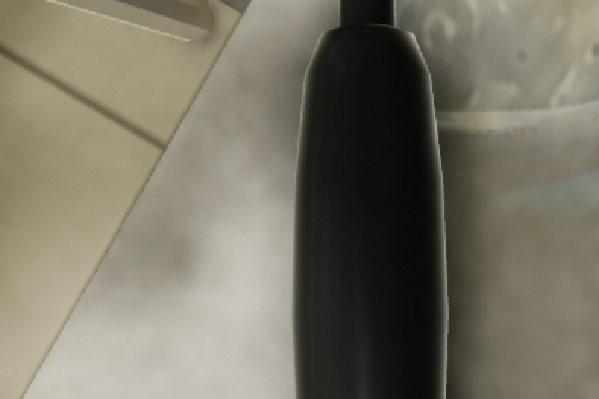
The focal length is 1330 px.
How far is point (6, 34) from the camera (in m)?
0.927
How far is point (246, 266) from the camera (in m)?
0.215
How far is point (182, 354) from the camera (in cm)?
21.6
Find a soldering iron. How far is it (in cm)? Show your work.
Pixel: (361, 289)
Opposite edges: (293, 265), (445, 265)
Apparent size = 445 - 293 = 152 px
Real size: about 2.3 cm
Depth = focal length * real size / apparent size = 1330 * 2.3 / 152 = 20.1 cm
